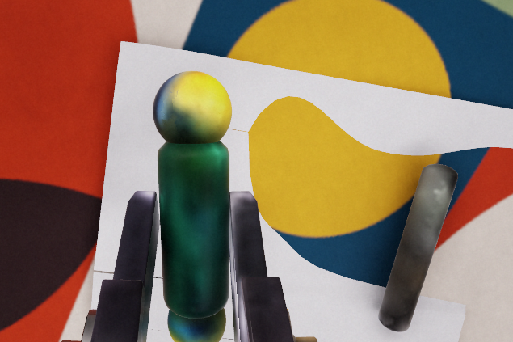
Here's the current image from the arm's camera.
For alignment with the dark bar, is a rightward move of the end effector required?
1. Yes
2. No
1.
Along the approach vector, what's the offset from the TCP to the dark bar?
0.022 metres.
